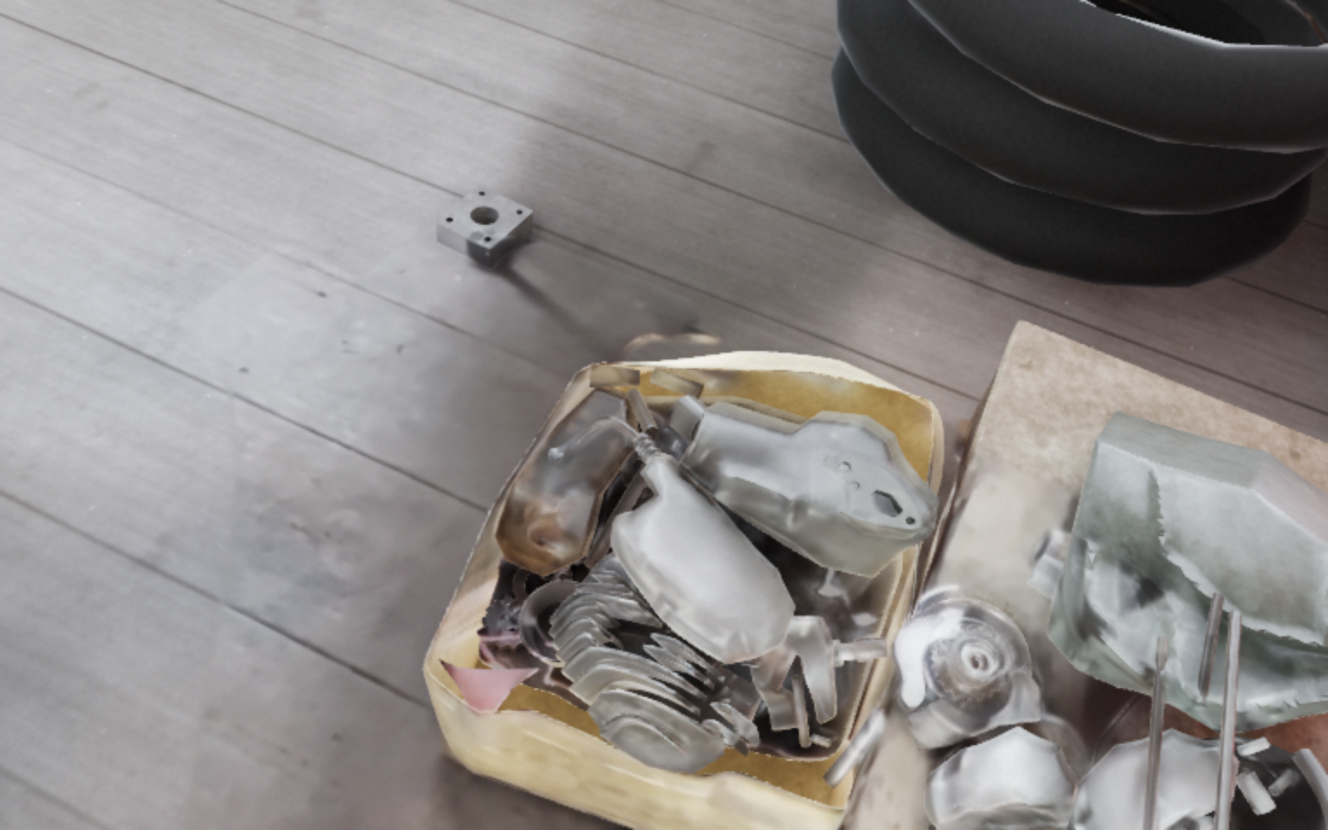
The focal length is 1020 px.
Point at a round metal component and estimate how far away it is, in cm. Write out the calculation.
Location: (965, 664)
Opposite edges: (893, 660), (1024, 639)
Size in pixels = sqrt((1024 - 893)^2 + (660 - 639)^2) = 133 px
True size ≈ 8.4 cm
Depth = focal length * true size / size in pixels = 1020 * 8.4 / 133 = 64.4 cm
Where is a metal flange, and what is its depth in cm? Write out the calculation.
Location: (486, 229)
Opposite edges: (449, 208), (520, 243)
Size in pixels = sqrt((520 - 449)^2 + (243 - 208)^2) = 79 px
True size ≈ 7.5 cm
Depth = focal length * true size / size in pixels = 1020 * 7.5 / 79 = 96.8 cm
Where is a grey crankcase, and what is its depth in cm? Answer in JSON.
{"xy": [777, 469], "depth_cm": 65.7}
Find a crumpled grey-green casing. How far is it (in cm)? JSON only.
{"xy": [1161, 571], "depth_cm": 56.0}
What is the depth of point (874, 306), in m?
1.001
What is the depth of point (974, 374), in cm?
95.7
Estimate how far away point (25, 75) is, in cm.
107.6
